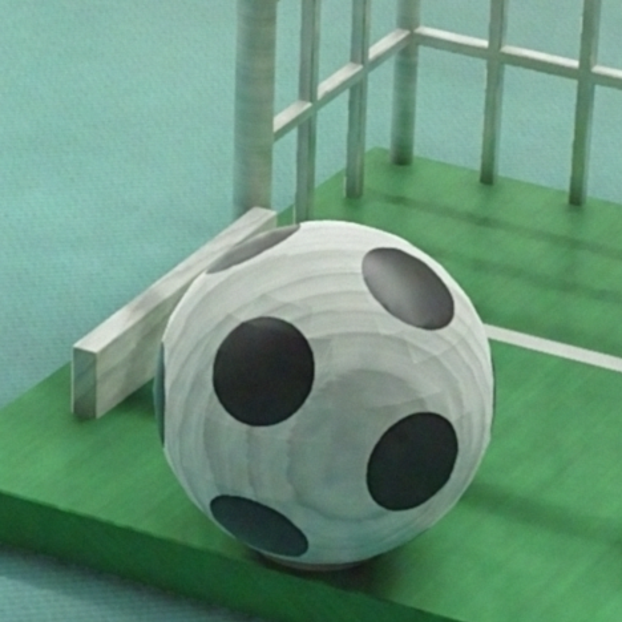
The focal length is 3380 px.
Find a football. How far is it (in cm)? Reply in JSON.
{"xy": [334, 368], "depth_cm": 41.3}
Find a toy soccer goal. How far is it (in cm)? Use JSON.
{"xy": [621, 436], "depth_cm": 47.8}
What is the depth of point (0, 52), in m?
0.606
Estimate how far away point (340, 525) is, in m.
0.420
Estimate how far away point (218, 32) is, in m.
0.621
